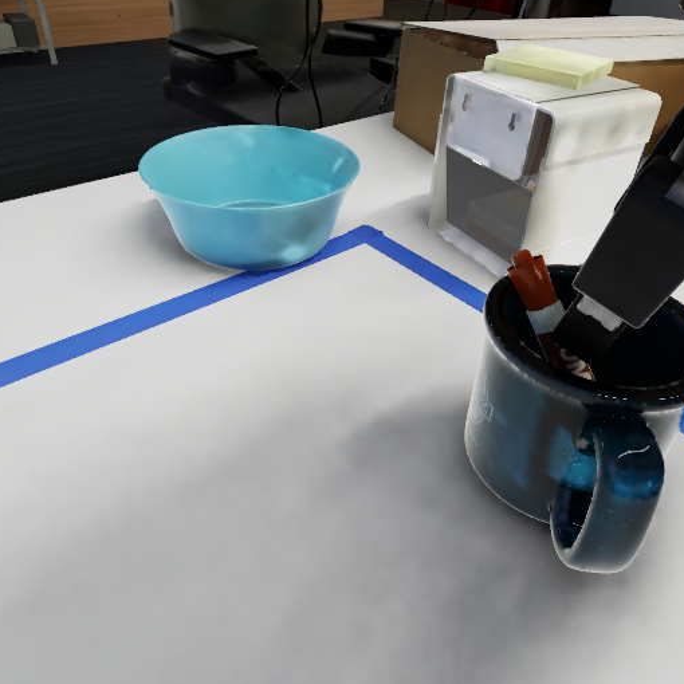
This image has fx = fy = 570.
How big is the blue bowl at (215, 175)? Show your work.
Physical span ~ 13.8 cm
Edges: (157, 197), (344, 197)
Span in the image = 344 - 157 = 187 px
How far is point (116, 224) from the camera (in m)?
0.51
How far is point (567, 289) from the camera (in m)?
0.30
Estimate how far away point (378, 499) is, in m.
0.29
